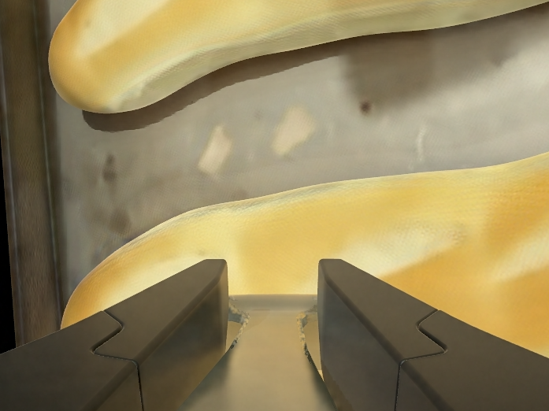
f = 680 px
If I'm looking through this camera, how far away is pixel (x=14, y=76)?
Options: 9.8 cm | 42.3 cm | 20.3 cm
42.3 cm
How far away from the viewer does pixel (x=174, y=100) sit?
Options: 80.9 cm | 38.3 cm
38.3 cm
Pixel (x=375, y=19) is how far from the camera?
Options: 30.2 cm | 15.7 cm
30.2 cm
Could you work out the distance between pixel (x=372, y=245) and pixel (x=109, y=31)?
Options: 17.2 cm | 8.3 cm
17.2 cm
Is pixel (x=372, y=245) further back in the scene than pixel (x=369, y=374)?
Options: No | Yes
Yes
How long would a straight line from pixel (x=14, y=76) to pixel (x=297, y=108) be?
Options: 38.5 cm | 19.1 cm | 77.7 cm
19.1 cm
